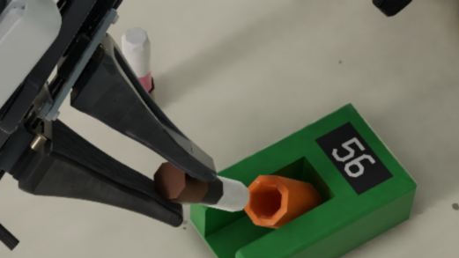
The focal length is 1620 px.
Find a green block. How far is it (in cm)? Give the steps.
Position in the image: (291, 236)
Edge pixels: (212, 251), (391, 151)
Size in the image = sqrt((391 - 212)^2 + (251 - 151)^2) = 205 px
True size ≈ 9.6 cm
Distance = focal length * true size / size in the image = 1620 * 9.6 / 205 = 75.9 cm
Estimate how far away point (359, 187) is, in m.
0.751
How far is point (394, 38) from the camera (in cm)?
83.7
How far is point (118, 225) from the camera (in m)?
0.776
